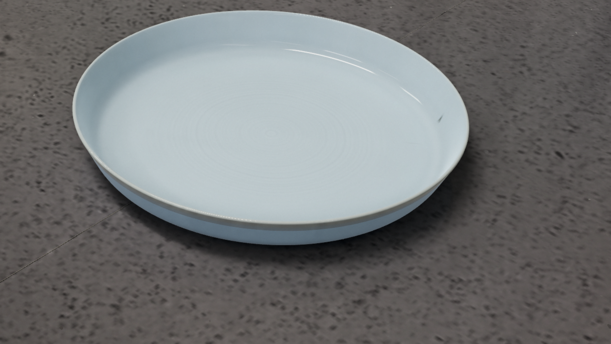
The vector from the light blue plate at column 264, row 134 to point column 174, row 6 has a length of 13 centimetres.
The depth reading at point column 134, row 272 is 34 centimetres.
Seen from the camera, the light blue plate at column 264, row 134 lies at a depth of 42 centimetres.
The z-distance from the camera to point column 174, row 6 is 51 centimetres.
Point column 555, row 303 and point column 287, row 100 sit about 16 centimetres from each other.
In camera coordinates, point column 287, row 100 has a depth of 44 centimetres.
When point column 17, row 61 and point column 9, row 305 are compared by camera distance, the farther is point column 17, row 61.
